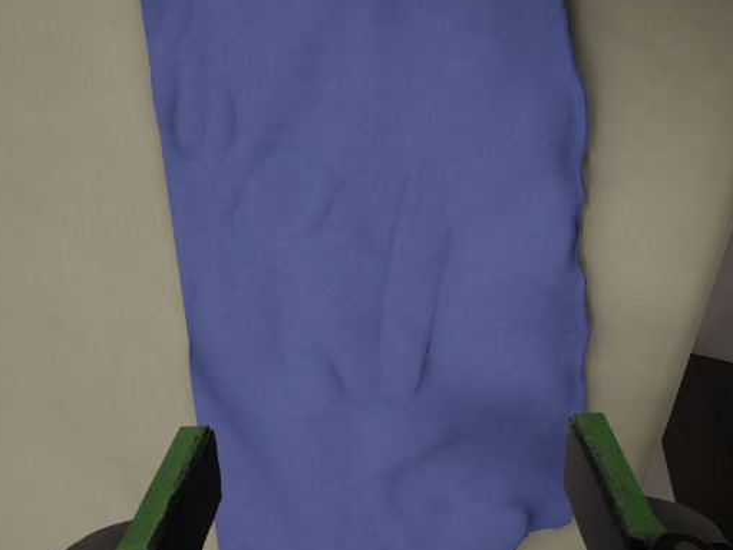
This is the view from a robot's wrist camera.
What is the depth value of the spot at pixel (261, 322) (mm)? Digits only.
395
Need the closer of the spot at pixel (485, 9) and the spot at pixel (386, 438) to the camera.
spot at pixel (485, 9)
How far off is the spot at pixel (284, 270) from whoever took this picture (mm)? Digits only.
377
